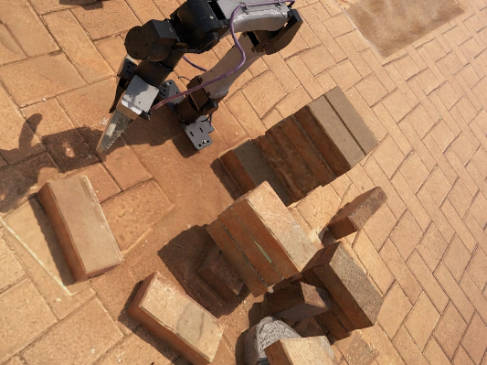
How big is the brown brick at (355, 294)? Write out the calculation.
True span ≈ 21.4 cm
Endpoints: (323, 249), (375, 322)
Span in the image = sqrt((375 - 323)^2 + (322 - 249)^2) = 90 px
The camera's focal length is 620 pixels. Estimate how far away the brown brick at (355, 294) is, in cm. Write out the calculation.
Distance from the camera = focal length * true span / span in the image = 620 * 21.4 / 90 = 147.4 cm
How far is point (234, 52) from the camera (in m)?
1.353
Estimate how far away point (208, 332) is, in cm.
129.3
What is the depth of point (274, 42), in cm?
126.1
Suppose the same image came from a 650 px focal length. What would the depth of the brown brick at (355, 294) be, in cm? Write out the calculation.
Distance from the camera = focal length * true span / span in the image = 650 * 21.4 / 90 = 154.6 cm
